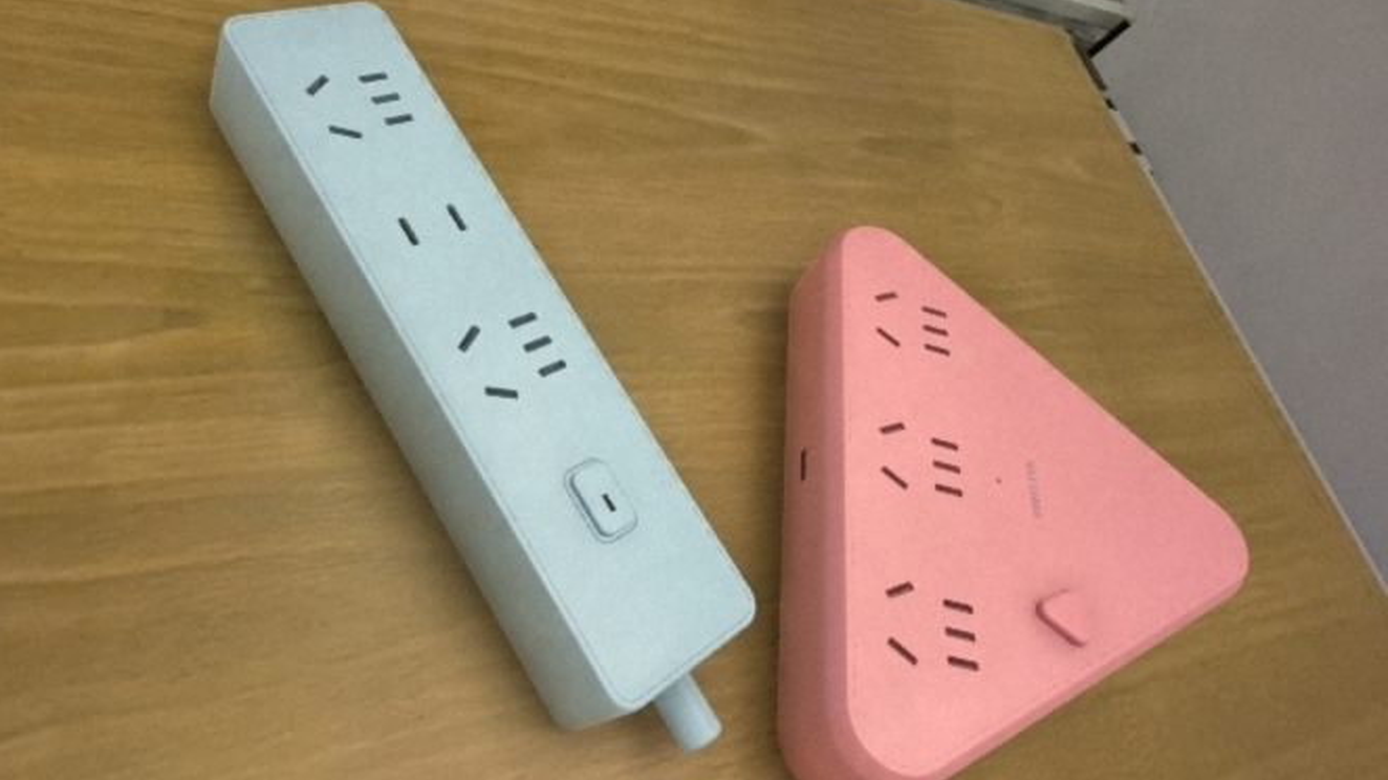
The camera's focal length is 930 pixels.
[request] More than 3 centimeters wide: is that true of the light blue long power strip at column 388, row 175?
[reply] Yes.
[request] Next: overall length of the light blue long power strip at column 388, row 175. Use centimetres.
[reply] Around 18.6 centimeters.
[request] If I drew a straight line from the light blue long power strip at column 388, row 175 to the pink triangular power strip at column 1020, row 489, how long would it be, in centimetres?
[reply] Around 17.0 centimeters.
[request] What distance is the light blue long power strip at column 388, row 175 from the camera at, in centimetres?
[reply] Around 20.9 centimeters.
